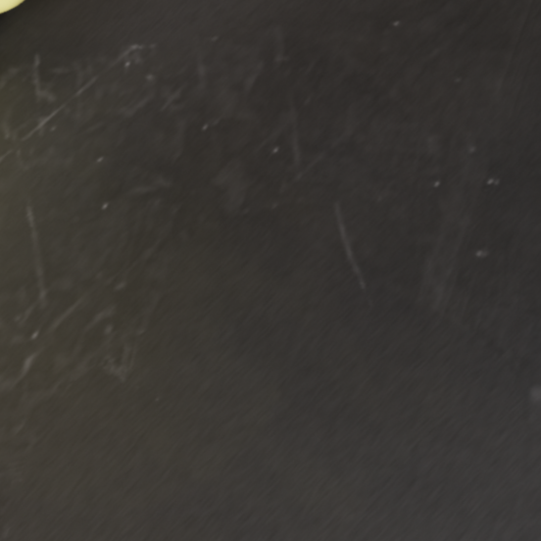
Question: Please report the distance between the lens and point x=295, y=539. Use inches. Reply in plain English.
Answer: 33.4 in or so.

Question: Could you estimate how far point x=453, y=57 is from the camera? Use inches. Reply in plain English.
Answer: Point x=453, y=57 sits about 36.2 in away.

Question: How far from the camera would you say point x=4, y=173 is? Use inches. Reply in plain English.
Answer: About 37.4 in.

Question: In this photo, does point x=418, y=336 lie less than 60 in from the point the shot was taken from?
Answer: Yes

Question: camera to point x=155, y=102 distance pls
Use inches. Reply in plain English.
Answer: Around 37.2 in.

